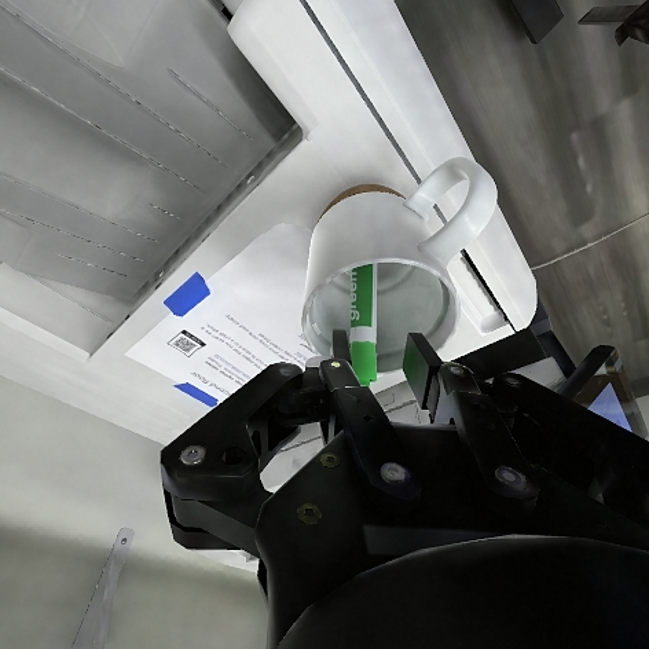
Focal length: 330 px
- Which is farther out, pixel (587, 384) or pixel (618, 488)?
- Farther: pixel (587, 384)
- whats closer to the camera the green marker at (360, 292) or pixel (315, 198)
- The green marker at (360, 292) is closer.
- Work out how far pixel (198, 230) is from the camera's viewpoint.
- Roughly 43.8 cm from the viewpoint.
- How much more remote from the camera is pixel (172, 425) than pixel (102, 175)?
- 18.2 cm.
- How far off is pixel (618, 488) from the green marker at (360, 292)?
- It comes to 15.1 cm.
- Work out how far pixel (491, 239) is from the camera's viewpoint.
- 28.8 cm or so.
